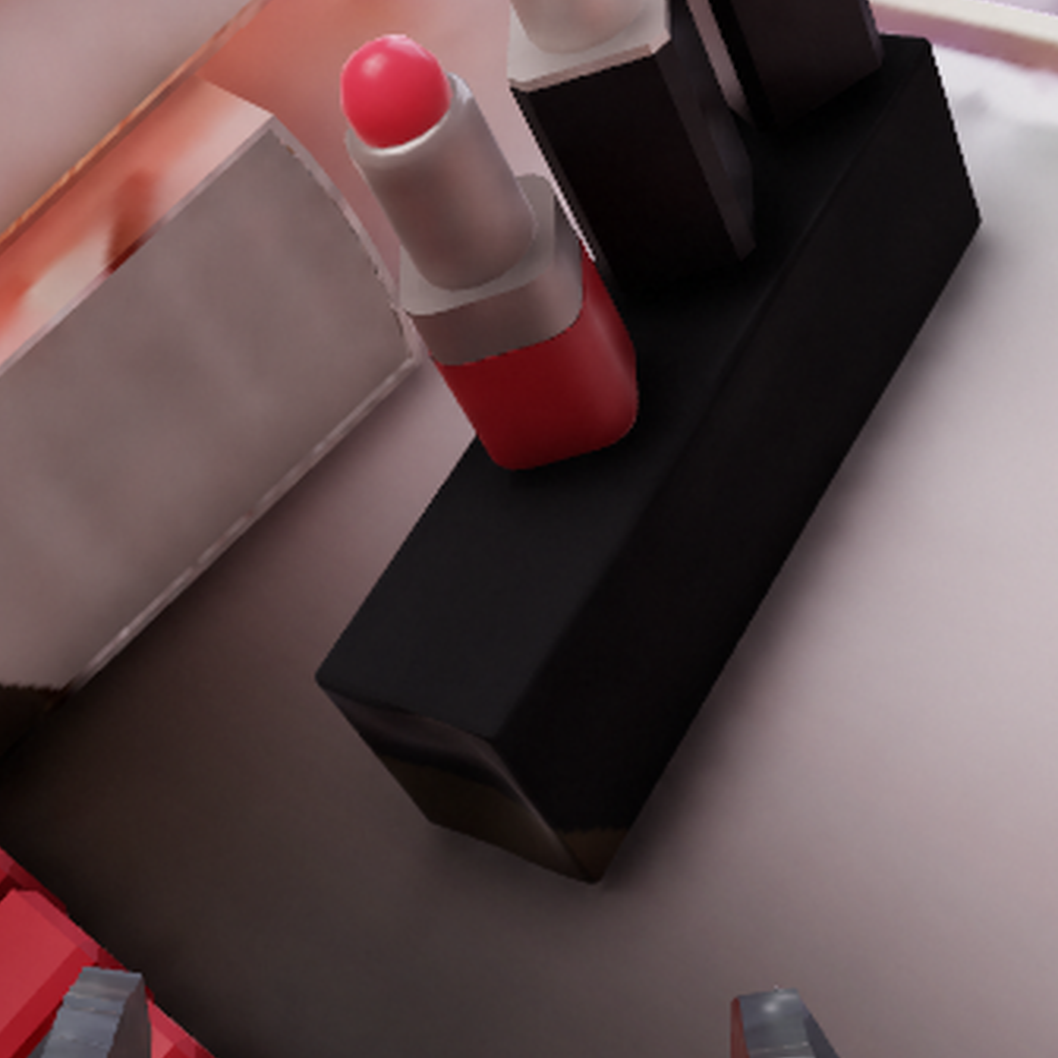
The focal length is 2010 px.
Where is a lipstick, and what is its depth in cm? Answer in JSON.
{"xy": [643, 89], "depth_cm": 24.2}
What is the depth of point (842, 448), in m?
0.29
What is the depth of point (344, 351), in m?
0.33
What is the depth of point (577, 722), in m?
0.25
